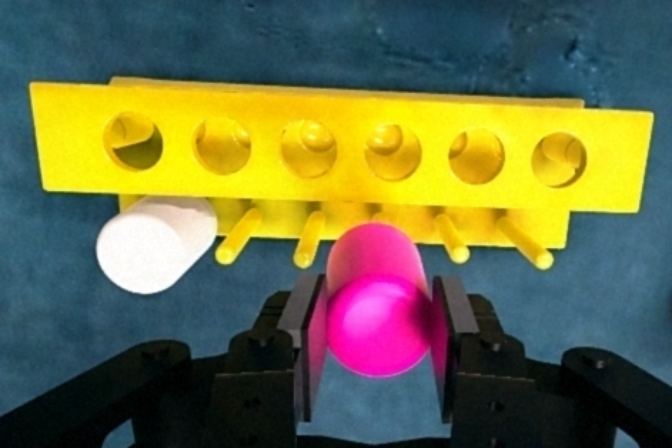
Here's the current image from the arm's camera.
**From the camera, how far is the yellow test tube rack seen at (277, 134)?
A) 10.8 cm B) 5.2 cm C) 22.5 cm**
C

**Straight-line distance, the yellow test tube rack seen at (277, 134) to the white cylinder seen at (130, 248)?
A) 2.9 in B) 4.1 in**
A

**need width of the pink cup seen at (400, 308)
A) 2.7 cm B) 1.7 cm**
A

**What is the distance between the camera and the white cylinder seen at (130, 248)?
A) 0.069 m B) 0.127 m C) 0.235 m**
C

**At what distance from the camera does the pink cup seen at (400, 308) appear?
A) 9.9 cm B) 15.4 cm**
B

